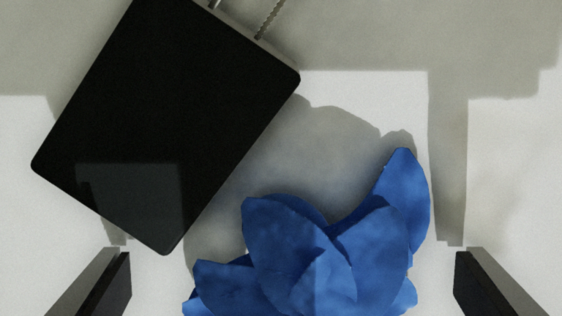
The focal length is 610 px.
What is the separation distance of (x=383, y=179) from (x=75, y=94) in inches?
3.01

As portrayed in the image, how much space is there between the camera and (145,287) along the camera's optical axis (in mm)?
172

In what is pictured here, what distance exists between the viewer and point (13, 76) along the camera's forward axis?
6.19 inches

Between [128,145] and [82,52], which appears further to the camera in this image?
[82,52]

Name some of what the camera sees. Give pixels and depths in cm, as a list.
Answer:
- black block (139, 153): 13.5 cm

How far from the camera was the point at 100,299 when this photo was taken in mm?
129

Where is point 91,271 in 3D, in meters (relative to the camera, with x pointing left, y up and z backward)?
(0.044, -0.026, -0.141)

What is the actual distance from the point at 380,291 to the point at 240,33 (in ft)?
0.210

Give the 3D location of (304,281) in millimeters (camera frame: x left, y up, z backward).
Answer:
(-5, -27, -134)

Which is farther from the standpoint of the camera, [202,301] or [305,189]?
[305,189]

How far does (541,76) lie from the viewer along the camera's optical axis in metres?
0.157

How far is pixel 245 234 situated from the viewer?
136mm

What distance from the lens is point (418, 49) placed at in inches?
6.11

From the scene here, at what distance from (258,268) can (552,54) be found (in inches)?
3.63

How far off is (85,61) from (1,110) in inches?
1.03

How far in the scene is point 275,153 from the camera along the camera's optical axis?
162 mm

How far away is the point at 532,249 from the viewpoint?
16.9cm
